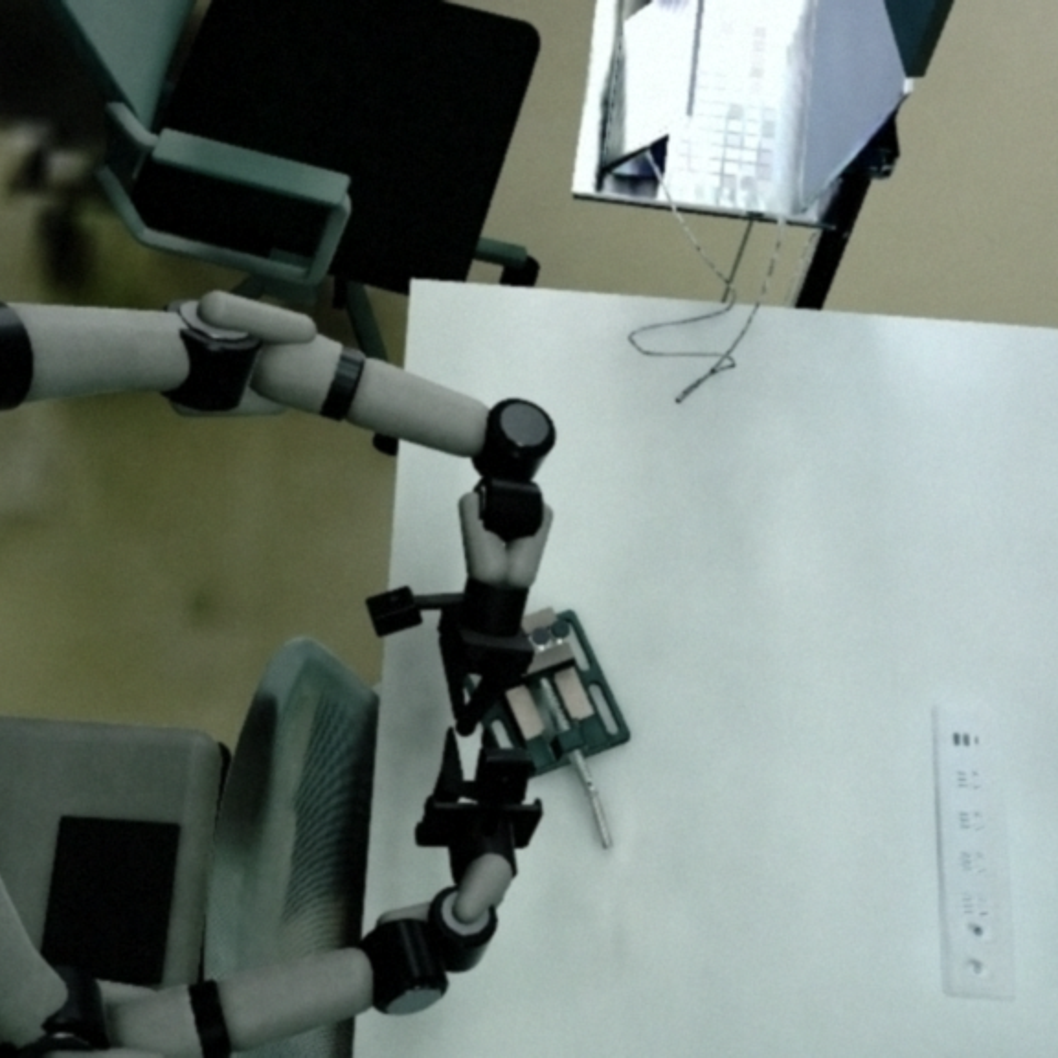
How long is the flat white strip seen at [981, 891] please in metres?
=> 0.29 metres.
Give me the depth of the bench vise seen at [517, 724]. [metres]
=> Estimated at 1.89 metres.
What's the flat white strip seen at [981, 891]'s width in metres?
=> It's about 0.07 metres across.
